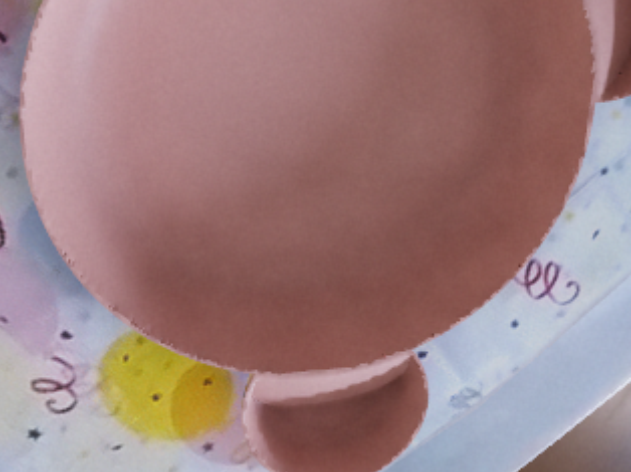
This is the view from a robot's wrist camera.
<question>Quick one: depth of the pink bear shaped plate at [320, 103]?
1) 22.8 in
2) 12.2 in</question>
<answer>2</answer>
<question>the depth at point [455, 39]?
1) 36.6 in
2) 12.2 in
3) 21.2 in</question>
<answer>2</answer>
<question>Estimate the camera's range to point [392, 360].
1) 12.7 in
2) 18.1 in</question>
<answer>1</answer>
